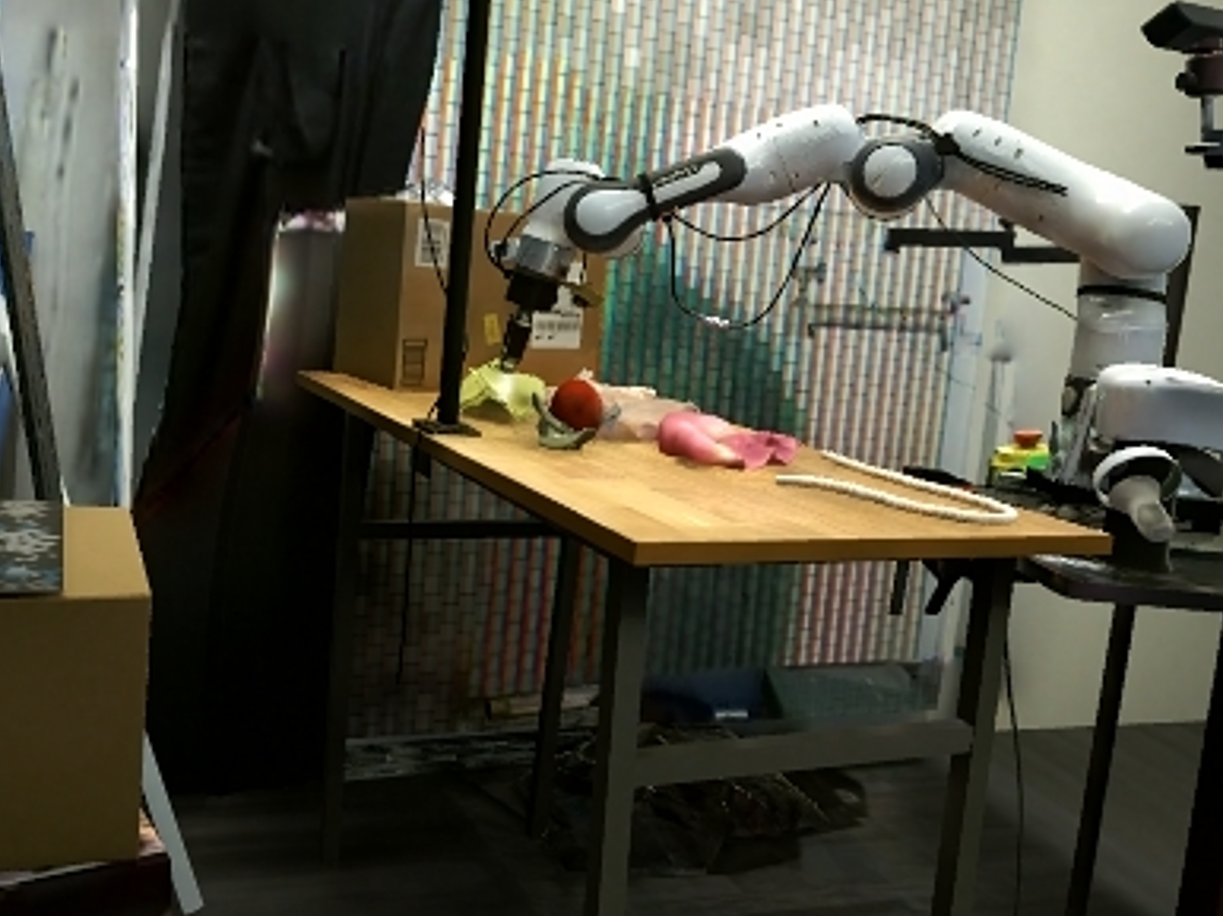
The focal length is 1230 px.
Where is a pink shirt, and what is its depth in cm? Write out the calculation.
Position in the image: (755, 451)
Opposite edges: (659, 429), (795, 458)
Apparent span = sqrt((795 - 659)**2 + (458 - 429)**2) = 139 px
Actual span ~ 18.1 cm
Depth = focal length * actual span / apparent span = 1230 * 18.1 / 139 = 160.2 cm
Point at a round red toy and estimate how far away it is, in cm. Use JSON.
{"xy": [559, 426], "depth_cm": 157.0}
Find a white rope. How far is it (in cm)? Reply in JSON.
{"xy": [1009, 515], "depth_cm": 133.2}
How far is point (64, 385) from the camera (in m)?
2.400
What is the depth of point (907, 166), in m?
1.623
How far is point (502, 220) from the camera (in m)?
2.060
